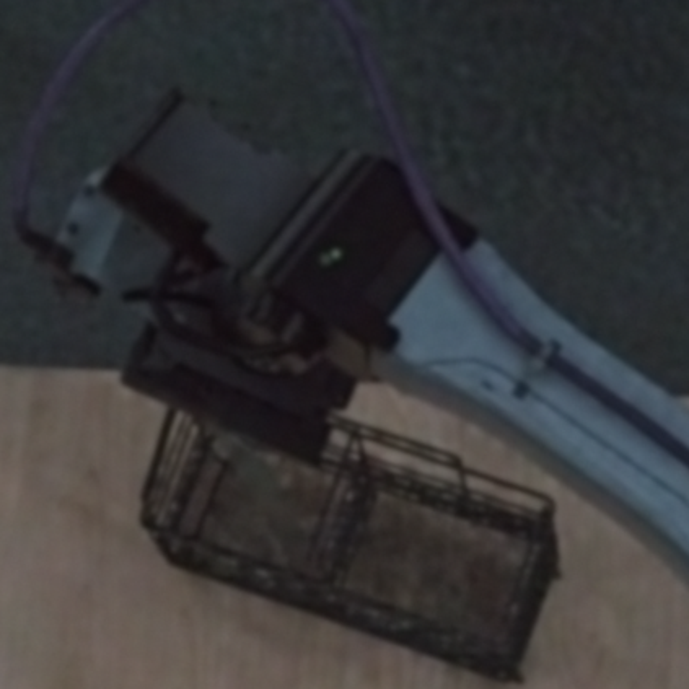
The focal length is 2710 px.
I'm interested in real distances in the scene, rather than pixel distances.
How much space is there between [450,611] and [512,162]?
32.77 inches

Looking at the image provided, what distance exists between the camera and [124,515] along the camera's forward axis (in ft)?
5.05

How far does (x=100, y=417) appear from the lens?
156.2cm

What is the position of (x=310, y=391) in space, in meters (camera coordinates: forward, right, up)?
(1.252, -0.016, -0.022)

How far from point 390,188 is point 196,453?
44.1cm

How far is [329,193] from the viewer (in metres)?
1.09

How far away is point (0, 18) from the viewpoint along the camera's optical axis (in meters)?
2.34

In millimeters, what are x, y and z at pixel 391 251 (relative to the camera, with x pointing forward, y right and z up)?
(1076, 19, 37)

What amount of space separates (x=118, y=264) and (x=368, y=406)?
13.58 inches

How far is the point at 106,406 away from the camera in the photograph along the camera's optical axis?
156.3 cm

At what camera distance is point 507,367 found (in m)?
1.06

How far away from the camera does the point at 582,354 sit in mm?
1066

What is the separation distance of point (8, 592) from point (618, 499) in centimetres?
56.6

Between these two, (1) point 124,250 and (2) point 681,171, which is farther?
(2) point 681,171

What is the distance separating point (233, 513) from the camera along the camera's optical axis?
4.933ft

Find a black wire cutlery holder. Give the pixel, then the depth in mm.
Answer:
(546, 552), 1414 mm
